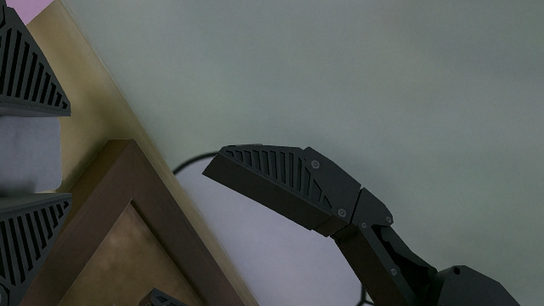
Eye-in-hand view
[INFO] estimated depth of the point at (167, 183): 41.4 centimeters
[INFO] spatial distance the point at (86, 213) to the point at (167, 183): 8.8 centimeters
[INFO] the point at (118, 271) ↔ the point at (59, 241) distance: 4.9 centimeters
[INFO] distance from camera to the point at (120, 152): 35.3 centimeters
[INFO] camera depth of the point at (59, 241): 31.6 centimeters
[INFO] the point at (158, 305) vs the point at (86, 213) farther: The point at (86, 213)
[INFO] the point at (118, 271) camera distance: 35.6 centimeters
